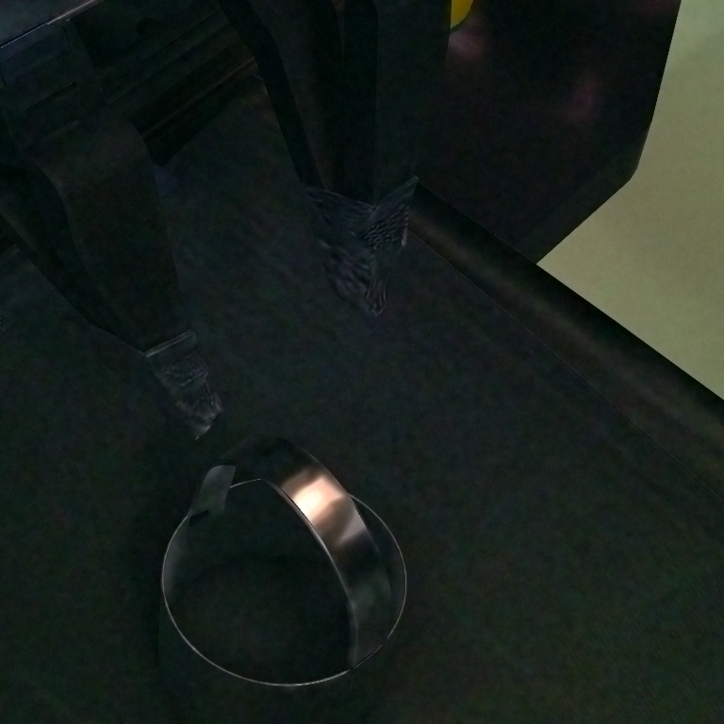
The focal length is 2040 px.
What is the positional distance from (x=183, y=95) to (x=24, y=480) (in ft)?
0.450

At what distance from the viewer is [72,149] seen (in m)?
0.348

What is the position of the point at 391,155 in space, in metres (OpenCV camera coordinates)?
(0.006, -0.041, 0.408)

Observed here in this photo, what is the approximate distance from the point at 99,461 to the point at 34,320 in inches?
1.91

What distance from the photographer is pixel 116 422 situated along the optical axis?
52.3 centimetres

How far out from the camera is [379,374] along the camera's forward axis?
54.2 cm

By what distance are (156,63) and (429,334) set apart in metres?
0.114

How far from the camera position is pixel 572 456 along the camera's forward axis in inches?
20.95

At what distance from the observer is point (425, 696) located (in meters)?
0.485

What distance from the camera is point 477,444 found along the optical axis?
53.1 cm

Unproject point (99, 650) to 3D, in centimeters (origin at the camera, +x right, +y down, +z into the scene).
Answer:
(-6.2, 6.8, 48.3)

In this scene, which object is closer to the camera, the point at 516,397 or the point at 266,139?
the point at 516,397

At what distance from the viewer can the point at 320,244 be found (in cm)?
43.2

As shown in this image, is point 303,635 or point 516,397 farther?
point 516,397

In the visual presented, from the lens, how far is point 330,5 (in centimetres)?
42.1

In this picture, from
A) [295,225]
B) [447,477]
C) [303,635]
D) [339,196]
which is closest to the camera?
[339,196]

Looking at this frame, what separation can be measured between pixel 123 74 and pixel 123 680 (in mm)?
183
